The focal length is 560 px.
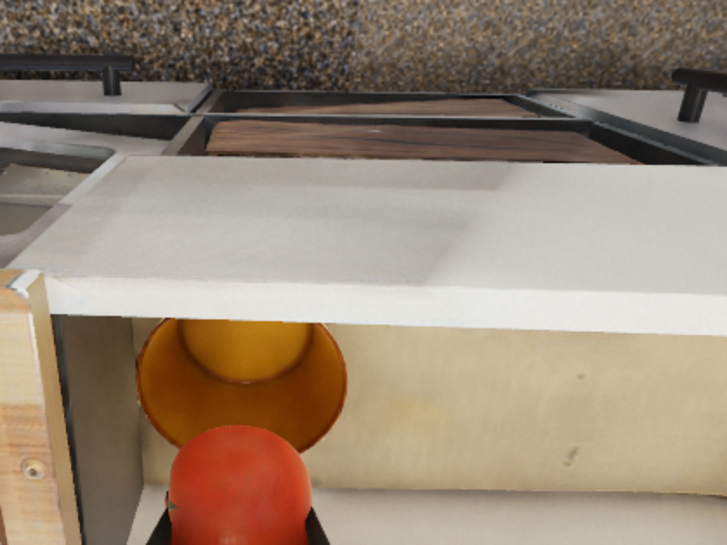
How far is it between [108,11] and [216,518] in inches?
23.29

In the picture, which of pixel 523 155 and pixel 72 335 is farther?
pixel 523 155

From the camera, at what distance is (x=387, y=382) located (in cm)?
27.7

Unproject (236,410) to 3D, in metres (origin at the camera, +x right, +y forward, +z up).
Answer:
(-0.059, 0.250, -0.061)

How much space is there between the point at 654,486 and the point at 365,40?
483 mm

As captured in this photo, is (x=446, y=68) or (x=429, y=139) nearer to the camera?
(x=429, y=139)

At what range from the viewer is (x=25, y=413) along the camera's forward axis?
150mm

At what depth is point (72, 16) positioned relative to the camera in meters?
0.552

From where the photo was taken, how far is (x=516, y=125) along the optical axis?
49.1 centimetres

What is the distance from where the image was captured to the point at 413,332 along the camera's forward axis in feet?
0.870

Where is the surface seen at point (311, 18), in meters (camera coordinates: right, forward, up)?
(-0.060, 0.594, 0.280)

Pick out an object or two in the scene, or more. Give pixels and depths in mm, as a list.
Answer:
- oven door [70,101]: 434 mm
- red tomato [219,540]: 148 mm

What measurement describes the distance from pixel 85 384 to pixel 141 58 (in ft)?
1.691

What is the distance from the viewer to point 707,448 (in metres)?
0.321

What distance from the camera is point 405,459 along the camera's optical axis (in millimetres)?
300

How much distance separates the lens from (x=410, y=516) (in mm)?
296

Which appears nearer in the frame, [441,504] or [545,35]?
[441,504]

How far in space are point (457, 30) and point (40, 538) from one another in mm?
608
